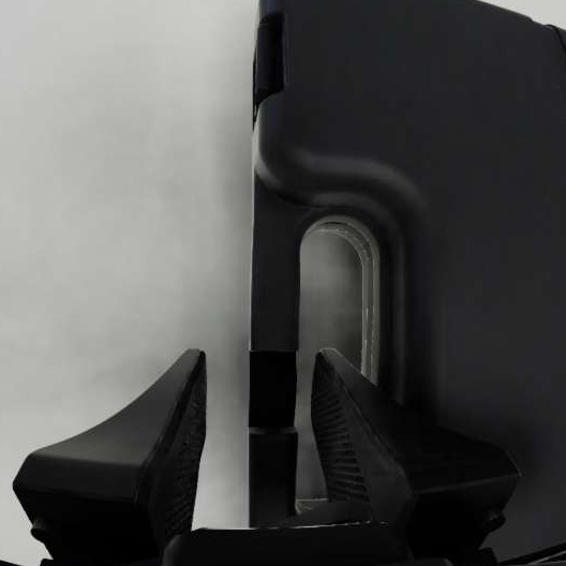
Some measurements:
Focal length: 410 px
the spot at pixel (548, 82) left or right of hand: right
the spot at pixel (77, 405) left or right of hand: left
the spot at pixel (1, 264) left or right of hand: left
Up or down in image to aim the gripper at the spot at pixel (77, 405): down
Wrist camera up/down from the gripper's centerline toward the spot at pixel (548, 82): up
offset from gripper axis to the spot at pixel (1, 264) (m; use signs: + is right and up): (-0.109, 0.024)
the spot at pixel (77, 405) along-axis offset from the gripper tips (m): 0.016
